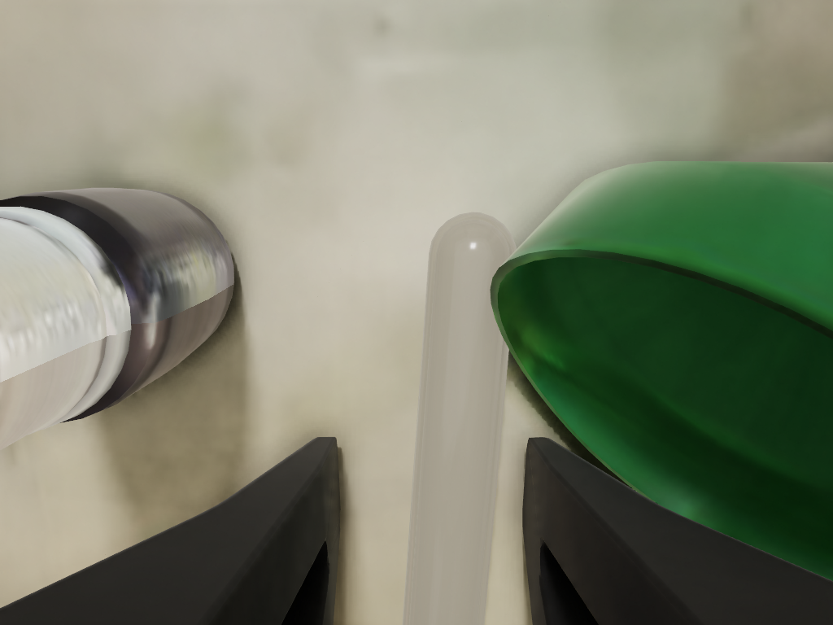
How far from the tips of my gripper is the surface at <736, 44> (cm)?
approx 6.9 centimeters
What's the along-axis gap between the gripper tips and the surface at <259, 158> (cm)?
1.2 centimeters forward.
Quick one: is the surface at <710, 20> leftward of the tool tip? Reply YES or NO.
NO
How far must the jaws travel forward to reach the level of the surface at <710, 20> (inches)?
I'd say 0.6 inches.
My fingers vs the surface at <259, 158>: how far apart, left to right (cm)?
Around 2.2 centimeters to the left.
